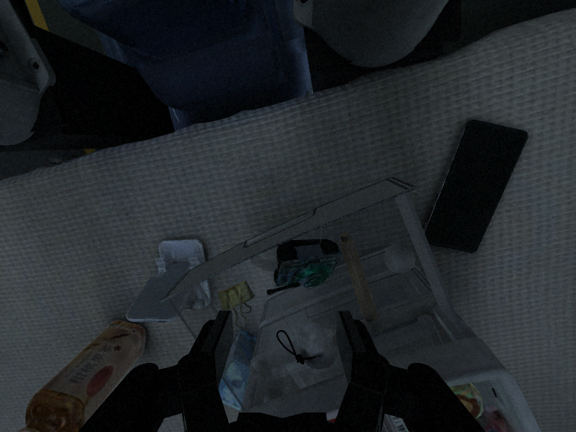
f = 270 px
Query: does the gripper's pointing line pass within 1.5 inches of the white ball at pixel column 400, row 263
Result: No
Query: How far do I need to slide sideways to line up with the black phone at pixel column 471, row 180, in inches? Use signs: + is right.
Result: 9.2
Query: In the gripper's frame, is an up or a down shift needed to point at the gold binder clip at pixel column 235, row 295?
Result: down
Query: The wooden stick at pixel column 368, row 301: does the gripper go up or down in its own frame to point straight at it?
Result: down
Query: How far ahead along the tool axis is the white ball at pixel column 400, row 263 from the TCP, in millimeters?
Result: 60
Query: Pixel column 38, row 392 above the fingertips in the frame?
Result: No
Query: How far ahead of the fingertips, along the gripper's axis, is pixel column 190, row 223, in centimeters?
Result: 23.5
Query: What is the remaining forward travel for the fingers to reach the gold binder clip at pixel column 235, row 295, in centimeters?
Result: 9.0
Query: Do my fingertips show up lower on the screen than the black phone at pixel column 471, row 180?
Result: Yes
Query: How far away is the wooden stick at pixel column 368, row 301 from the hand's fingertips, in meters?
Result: 0.109
